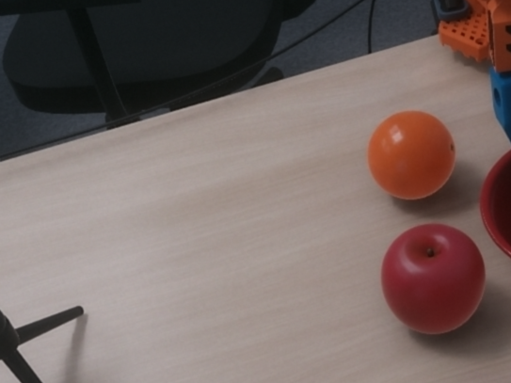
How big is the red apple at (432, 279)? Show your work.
Actual span ≈ 8.0 cm
Edges: (432, 223), (432, 333)
Span in the image = 333 − 223 = 110 px
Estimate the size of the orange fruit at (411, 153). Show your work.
Actual span ≈ 7.1 cm
Edges: (379, 186), (442, 123)
Span in the image = √((442 − 379)² + (186 − 123)²) = 89 px
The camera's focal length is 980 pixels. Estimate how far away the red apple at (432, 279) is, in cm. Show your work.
Depth = focal length × actual span / span in the image = 980 × 8.0 / 110 = 71.3 cm
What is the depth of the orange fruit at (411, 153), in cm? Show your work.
Depth = focal length × actual span / span in the image = 980 × 7.1 / 89 = 78.2 cm
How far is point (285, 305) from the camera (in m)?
0.781
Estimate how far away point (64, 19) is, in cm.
165.7
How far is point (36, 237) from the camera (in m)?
0.900
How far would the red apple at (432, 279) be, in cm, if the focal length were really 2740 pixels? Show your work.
Depth = focal length × actual span / span in the image = 2740 × 8.0 / 110 = 199.3 cm
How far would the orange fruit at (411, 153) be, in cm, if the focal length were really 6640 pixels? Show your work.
Depth = focal length × actual span / span in the image = 6640 × 7.1 / 89 = 529.7 cm
